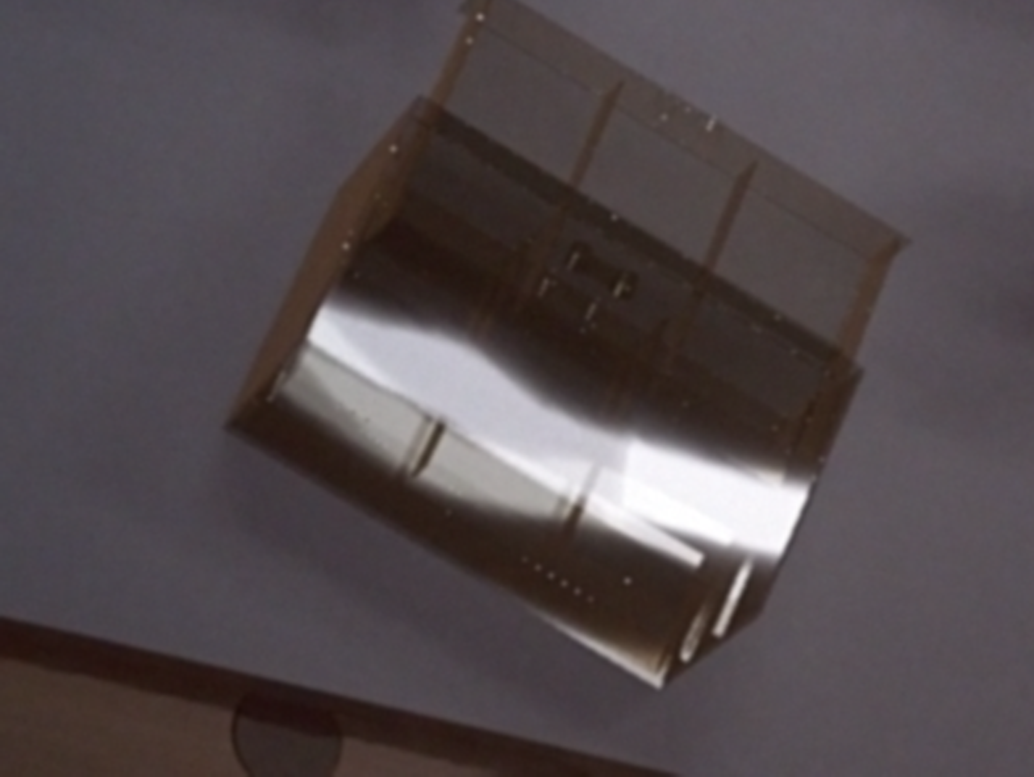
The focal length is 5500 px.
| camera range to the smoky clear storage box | 2.4 m |
